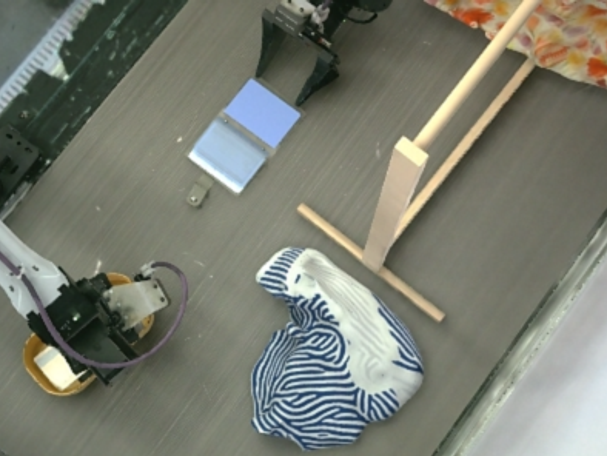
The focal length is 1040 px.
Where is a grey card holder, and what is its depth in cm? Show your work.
Position in the image: (265, 120)
Opposite edges: (188, 202), (281, 92)
Size in the image = sqrt((281 - 188)**2 + (202 - 92)**2) = 144 px
True size ~ 21.9 cm
Depth = focal length * true size / size in the image = 1040 * 21.9 / 144 = 158.2 cm
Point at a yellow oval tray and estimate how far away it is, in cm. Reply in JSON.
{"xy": [34, 342], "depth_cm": 146.4}
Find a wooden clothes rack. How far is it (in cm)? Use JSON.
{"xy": [382, 231], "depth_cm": 121.8}
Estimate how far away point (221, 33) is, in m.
1.569
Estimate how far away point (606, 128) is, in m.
1.561
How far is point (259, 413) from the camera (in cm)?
146.2
